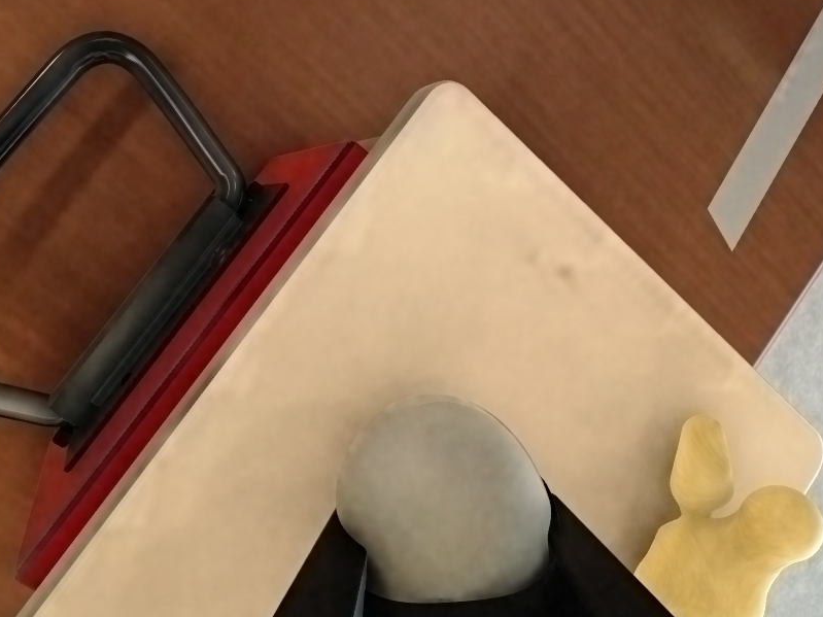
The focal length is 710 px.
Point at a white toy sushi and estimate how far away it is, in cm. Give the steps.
Pixel: (433, 472)
Opposite edges: (366, 571), (547, 541)
Apparent size = √((547 - 366)² + (571 - 541)²) = 183 px
True size ≈ 2.7 cm
Depth = focal length · true size / apparent size = 710 · 2.7 / 183 = 10.5 cm
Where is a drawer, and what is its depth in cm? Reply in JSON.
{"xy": [145, 368], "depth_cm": 16.4}
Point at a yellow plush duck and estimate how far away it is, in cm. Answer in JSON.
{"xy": [708, 550], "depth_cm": 15.2}
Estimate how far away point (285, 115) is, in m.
0.233
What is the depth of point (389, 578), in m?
0.100
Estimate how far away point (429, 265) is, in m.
0.144
